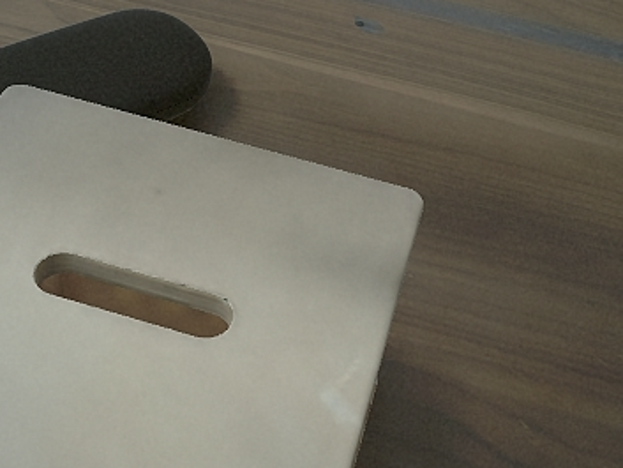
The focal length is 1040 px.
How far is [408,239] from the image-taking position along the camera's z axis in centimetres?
32.9

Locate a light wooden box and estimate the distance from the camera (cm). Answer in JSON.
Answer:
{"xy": [13, 408], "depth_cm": 27.0}

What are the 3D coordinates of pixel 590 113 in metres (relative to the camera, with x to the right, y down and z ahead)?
(0.151, -0.065, 0.563)

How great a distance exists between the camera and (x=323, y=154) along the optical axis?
1.694ft

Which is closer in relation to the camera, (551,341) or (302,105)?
(551,341)

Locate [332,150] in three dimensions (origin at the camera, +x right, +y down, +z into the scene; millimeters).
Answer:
(11, -42, 519)

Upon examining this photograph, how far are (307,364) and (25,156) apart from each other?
0.118 meters

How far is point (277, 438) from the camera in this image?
27.4cm

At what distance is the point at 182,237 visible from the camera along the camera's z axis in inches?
12.52

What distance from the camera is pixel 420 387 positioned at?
427mm

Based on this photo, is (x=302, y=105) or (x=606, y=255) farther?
(x=302, y=105)

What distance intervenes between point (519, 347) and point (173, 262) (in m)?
0.194

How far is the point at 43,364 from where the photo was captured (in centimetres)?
28.1

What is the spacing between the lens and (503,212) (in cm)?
50.3

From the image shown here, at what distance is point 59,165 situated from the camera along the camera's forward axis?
0.333 metres

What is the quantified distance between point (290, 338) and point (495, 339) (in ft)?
0.575

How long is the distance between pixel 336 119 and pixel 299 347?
25.8 centimetres

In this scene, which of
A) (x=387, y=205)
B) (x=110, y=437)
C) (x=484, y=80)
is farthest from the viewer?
(x=484, y=80)
